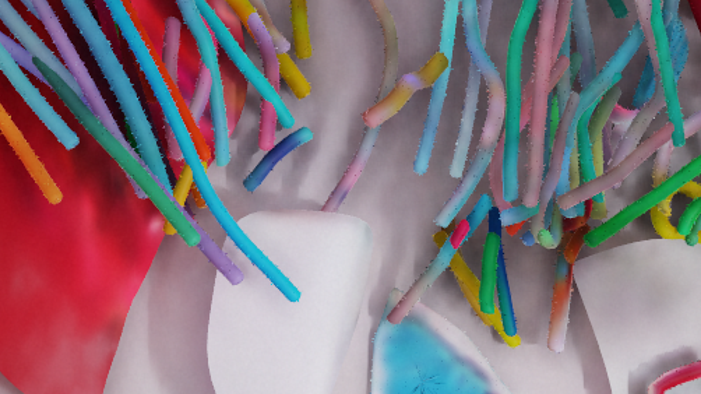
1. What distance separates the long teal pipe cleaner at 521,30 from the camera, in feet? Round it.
4
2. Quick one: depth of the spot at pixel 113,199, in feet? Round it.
4
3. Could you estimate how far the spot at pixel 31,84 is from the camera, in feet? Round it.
4
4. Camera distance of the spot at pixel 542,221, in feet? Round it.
4
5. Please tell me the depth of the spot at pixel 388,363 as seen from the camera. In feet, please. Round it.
4
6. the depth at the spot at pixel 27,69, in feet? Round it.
4
